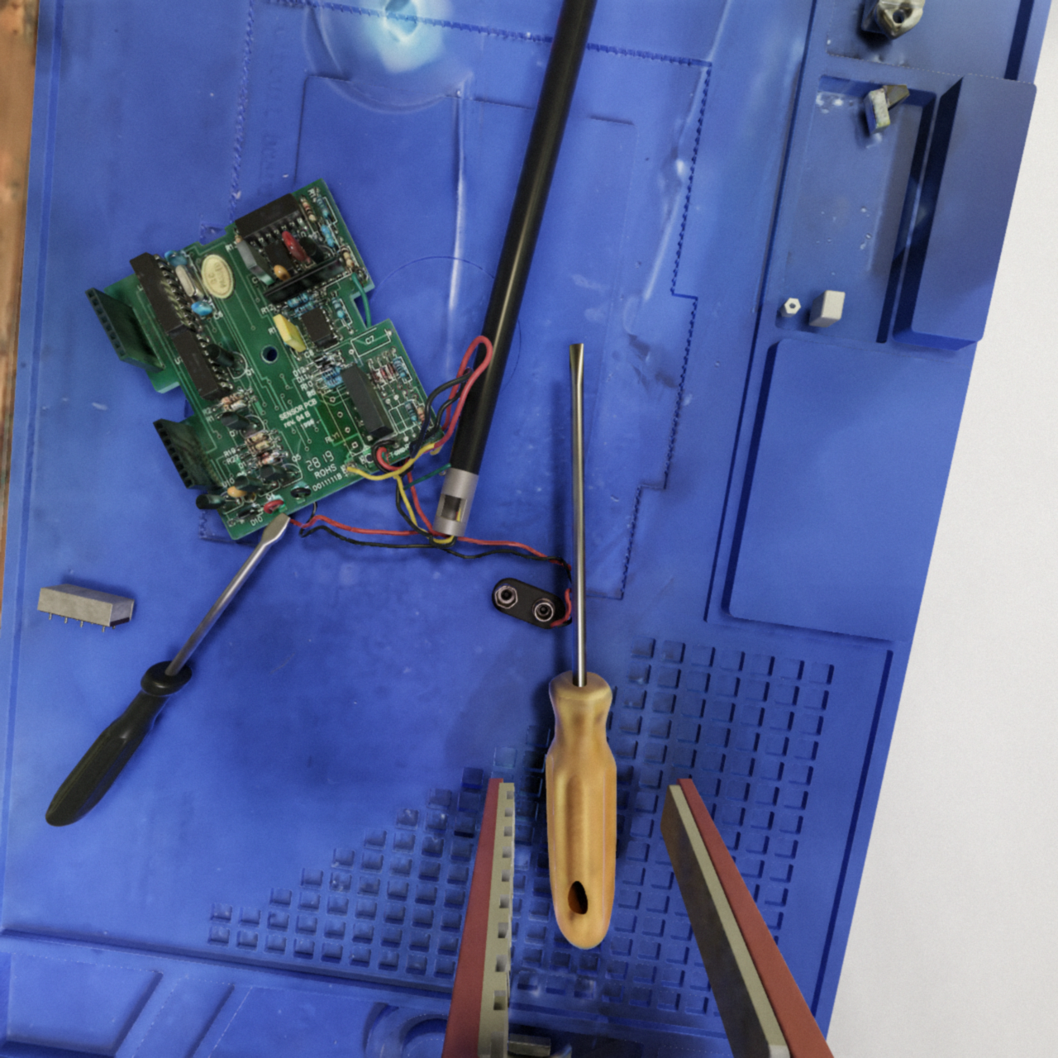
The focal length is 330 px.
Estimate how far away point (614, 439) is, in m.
0.106
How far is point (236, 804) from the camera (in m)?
0.112
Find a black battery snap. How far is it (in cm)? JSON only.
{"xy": [518, 605], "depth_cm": 10.5}
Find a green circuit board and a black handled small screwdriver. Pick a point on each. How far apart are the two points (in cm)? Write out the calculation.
Green circuit board: at (247, 403), depth ≈ 10.0 cm
Black handled small screwdriver: at (111, 748), depth ≈ 10.0 cm
Difference in the image plane ≈ 11.3 cm
Depth difference = 10.0 − 10.0 = 0.0 cm
Distance = √(difference in the image plane² + depth difference²) = √(11.3² + 0.0²) = 11.3 cm
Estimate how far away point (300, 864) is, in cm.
11.3
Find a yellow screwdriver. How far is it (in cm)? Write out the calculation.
Pixel: (583, 883)
Opposite edges: (581, 343), (581, 948)
Size in pixels = 948 − 343 = 605 px
Physical size ≈ 17.1 cm
Distance from the camera = focal length × physical size / size in pixels = 330 × 17.1 / 605 = 9.3 cm
